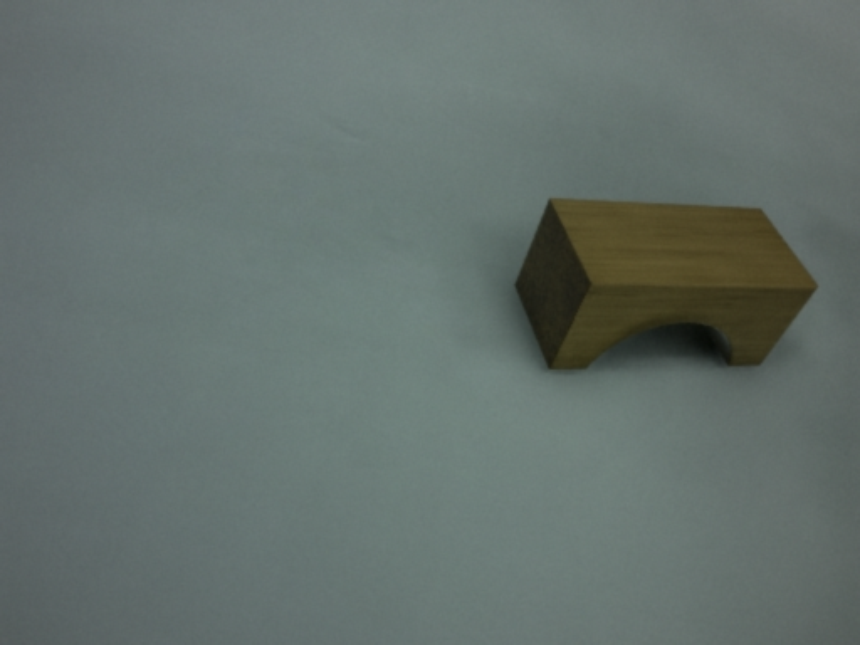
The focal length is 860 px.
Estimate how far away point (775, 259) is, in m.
0.199
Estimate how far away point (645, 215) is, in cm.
20.0
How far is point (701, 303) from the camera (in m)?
0.190
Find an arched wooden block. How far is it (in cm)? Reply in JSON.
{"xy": [701, 261], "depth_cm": 19.2}
